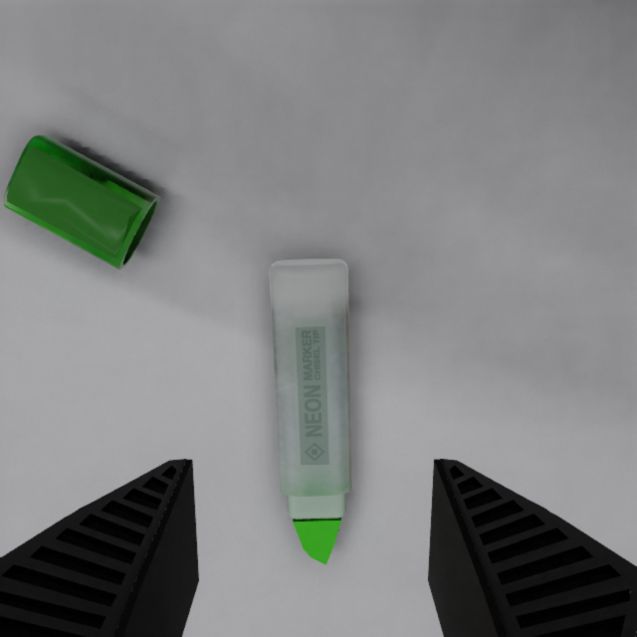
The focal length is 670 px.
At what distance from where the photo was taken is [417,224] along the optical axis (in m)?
0.207

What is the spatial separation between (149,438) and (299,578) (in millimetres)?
74

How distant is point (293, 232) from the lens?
208mm

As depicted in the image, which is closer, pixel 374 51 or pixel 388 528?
pixel 374 51

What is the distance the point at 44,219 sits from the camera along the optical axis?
0.625ft

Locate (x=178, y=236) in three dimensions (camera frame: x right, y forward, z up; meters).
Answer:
(-0.043, 0.208, 0.025)

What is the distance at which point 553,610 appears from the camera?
0.090 meters

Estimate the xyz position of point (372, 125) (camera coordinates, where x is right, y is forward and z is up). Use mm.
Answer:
(16, 200, 57)

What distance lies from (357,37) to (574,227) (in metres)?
0.087

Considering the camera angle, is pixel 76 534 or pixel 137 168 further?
pixel 137 168

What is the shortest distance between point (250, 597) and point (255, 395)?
0.078m

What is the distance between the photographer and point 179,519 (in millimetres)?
118

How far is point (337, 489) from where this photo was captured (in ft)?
0.705

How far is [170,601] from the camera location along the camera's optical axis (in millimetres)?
111

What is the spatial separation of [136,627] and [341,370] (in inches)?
4.76

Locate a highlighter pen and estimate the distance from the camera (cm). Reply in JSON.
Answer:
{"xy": [305, 304], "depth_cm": 19.9}

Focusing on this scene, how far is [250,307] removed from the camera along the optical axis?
0.214m
